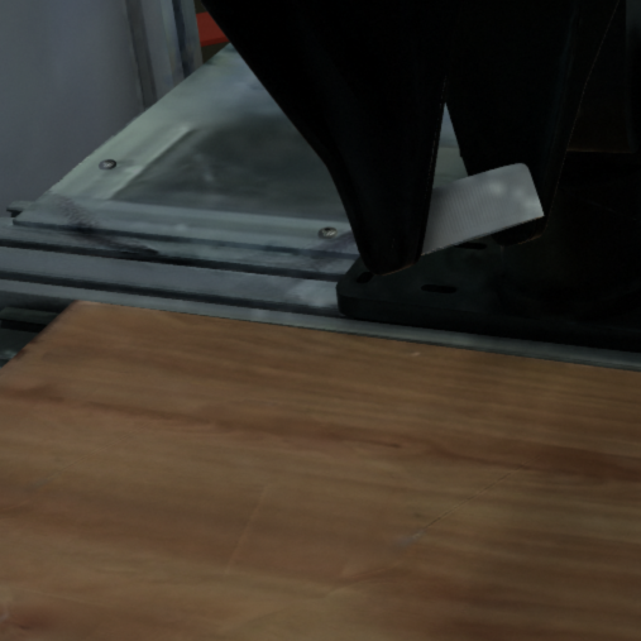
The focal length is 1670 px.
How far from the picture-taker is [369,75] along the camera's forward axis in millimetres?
348

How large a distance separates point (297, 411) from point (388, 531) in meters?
0.090

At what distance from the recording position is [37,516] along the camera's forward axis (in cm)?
61.9

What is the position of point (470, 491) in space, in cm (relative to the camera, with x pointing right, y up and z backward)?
(5.4, -6.1, -60.2)

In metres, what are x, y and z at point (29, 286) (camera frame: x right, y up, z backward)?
(-0.135, 0.016, -0.782)

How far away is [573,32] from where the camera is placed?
0.355 meters

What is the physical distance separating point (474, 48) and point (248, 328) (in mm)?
357

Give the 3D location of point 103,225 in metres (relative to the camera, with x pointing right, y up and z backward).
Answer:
(-0.107, 0.047, -0.822)

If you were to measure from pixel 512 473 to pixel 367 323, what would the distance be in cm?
13.0

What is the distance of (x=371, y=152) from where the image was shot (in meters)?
0.358

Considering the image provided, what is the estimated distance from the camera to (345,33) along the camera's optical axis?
347 millimetres

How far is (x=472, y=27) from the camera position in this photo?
14.91 inches

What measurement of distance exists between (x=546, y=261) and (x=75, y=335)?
210 millimetres

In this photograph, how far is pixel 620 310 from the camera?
678 millimetres

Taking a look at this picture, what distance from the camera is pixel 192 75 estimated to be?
989 millimetres

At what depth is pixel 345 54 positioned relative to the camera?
1.134ft

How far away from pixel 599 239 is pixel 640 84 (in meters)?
0.075

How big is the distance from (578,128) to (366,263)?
26.9cm
